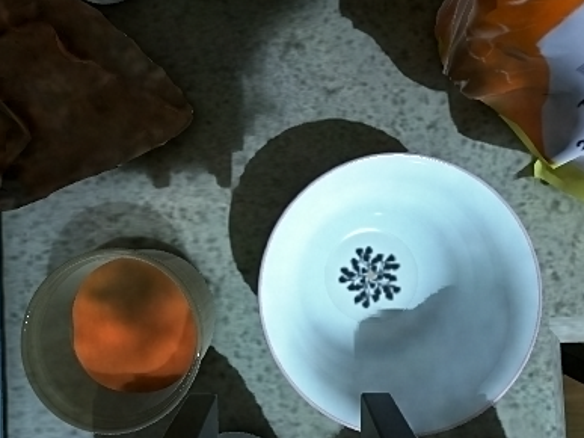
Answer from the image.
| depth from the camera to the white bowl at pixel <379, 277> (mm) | 226 |
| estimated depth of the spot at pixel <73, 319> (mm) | 210 |
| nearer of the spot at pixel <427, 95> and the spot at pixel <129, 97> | spot at pixel <129, 97> |
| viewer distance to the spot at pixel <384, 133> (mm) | 235 |
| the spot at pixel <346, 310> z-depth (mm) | 225 |
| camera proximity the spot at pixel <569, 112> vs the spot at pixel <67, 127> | spot at pixel <569, 112> |
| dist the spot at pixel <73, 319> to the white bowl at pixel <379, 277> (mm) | 209 |
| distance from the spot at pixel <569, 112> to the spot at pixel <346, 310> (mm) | 166 |
